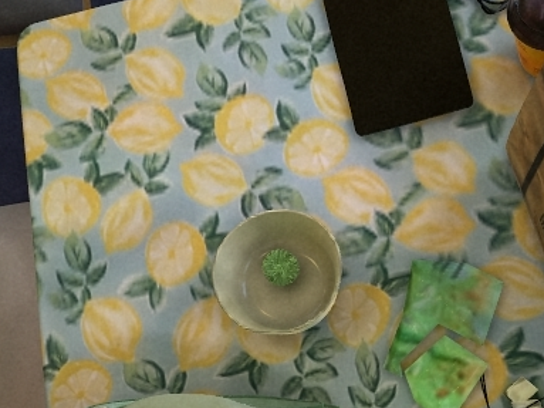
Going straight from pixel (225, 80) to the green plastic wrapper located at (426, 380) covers 0.46 metres.
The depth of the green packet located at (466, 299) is 1.22 metres.
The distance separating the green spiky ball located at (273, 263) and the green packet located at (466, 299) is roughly 0.22 metres.
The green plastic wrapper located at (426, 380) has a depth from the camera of 1.19 metres.
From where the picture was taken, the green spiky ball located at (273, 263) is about 1.24 metres away.
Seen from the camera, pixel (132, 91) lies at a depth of 1.40 metres.
